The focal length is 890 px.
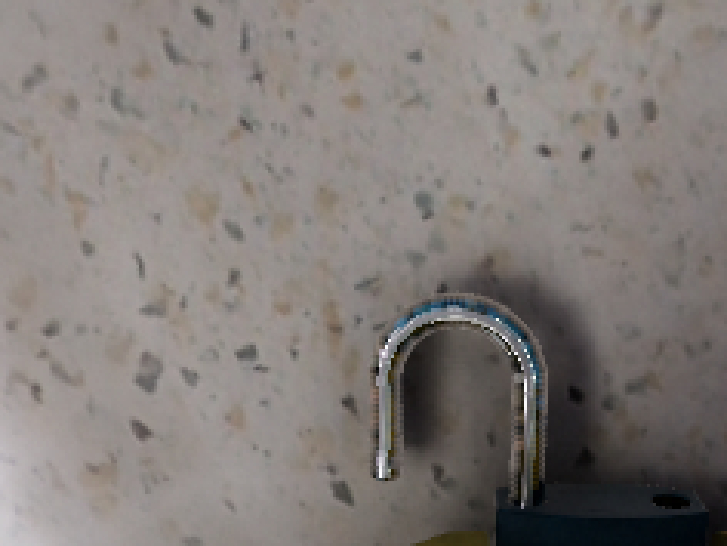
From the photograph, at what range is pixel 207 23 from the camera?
0.11m

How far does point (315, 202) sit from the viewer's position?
0.355ft

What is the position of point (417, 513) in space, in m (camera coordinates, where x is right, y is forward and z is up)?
(0.007, 0.112, -0.031)

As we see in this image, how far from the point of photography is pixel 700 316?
0.343 feet

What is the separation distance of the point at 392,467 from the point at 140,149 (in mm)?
47

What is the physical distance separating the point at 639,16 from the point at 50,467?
0.293 feet

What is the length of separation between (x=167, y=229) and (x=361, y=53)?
3.0 cm

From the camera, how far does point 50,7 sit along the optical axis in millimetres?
109

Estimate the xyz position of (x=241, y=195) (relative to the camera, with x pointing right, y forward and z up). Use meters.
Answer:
(-0.014, 0.109, 0.008)

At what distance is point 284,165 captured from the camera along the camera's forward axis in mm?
108

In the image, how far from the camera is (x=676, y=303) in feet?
0.34

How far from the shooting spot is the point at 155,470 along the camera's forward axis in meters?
0.12

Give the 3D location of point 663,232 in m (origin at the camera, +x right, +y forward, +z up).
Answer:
(0.035, 0.104, 0.004)

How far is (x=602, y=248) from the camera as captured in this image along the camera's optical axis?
105 mm

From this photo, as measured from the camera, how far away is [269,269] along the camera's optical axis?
0.11 m

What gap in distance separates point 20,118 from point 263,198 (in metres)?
0.03
